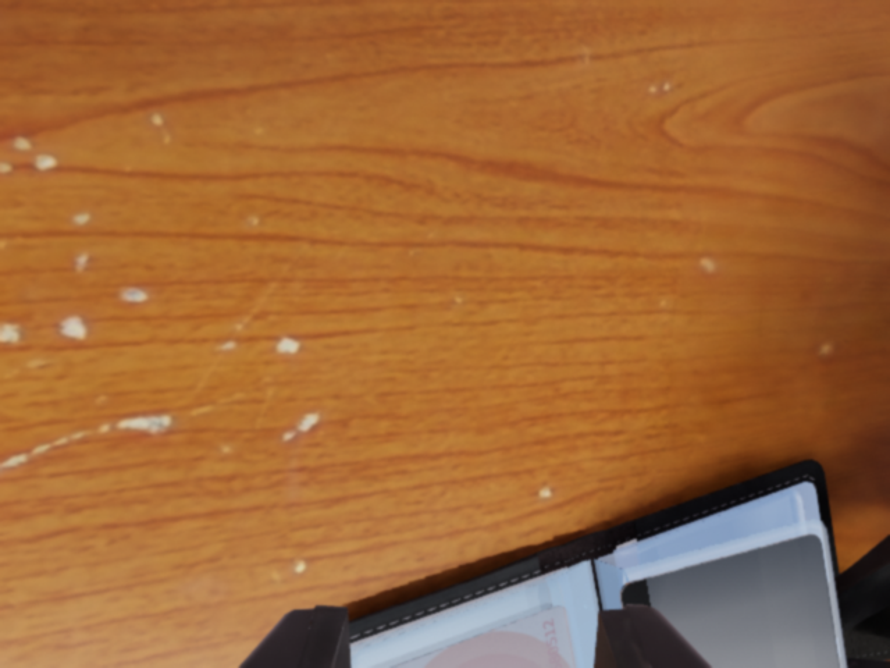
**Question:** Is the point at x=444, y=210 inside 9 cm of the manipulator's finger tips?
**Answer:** No.

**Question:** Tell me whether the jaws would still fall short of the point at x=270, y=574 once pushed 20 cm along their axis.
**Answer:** No.

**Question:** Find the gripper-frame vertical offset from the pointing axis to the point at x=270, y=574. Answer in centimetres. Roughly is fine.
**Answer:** 8 cm down.

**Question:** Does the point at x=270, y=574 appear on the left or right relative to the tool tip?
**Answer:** Left.

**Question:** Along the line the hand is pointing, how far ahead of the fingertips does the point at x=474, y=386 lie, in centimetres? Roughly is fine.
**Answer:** 14 cm.

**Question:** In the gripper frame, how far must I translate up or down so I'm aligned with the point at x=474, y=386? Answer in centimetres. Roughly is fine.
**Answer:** 5 cm down.

